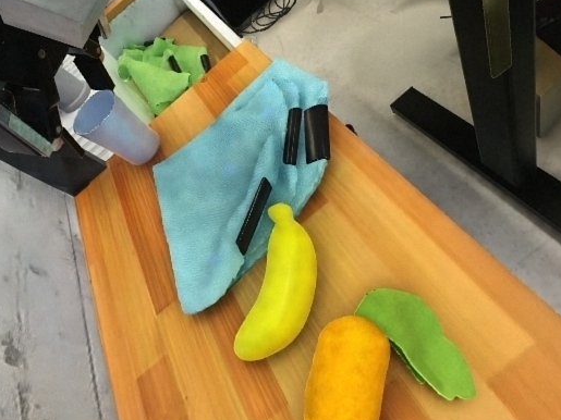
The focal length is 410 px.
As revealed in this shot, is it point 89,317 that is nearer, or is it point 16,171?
point 89,317

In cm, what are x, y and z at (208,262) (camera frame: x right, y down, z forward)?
(-5.1, 3.5, 29.1)

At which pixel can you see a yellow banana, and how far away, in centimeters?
[293, 303], 23.5 centimeters

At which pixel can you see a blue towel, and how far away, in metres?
(282, 151), 0.304 metres

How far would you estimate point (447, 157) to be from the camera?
0.875m

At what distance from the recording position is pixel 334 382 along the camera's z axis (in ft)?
0.639

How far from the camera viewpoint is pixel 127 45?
0.665m

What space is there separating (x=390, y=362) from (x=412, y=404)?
2.0 centimetres

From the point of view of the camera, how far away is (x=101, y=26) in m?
0.319

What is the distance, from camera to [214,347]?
276mm

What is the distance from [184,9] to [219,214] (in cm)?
51.4

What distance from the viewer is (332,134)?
304 millimetres

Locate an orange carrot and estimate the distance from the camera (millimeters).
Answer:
[415,329], 217 millimeters

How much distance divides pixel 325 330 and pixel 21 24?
7.91 inches

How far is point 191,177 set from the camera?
34.0cm

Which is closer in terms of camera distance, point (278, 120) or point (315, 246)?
point (315, 246)

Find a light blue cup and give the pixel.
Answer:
(107,120)

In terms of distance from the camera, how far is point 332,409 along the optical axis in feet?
0.631

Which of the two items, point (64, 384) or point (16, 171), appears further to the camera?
point (16, 171)

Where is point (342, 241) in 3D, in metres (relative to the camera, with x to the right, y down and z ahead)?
(0.039, 0.018, 0.264)

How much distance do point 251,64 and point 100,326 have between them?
26.4 centimetres
